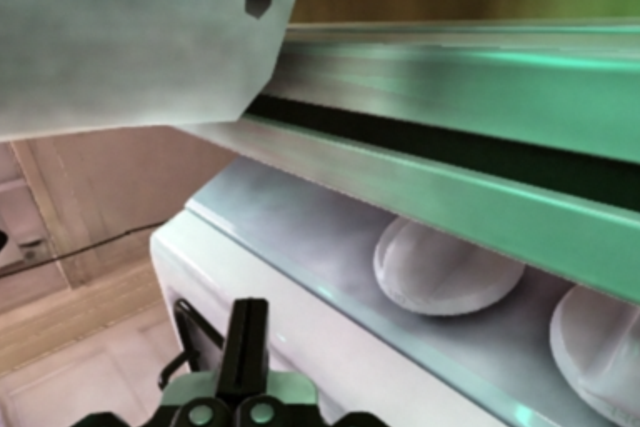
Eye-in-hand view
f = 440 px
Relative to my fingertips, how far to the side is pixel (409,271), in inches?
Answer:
right by 2.0 inches
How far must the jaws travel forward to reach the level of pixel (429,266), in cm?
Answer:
2.1 centimetres
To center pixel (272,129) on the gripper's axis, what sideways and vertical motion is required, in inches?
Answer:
right by 0.3 inches; up by 2.0 inches
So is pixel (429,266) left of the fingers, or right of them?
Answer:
right
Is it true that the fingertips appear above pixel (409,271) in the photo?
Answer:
no
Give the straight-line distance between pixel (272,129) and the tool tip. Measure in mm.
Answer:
59 millimetres
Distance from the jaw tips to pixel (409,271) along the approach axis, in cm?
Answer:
1.8 centimetres
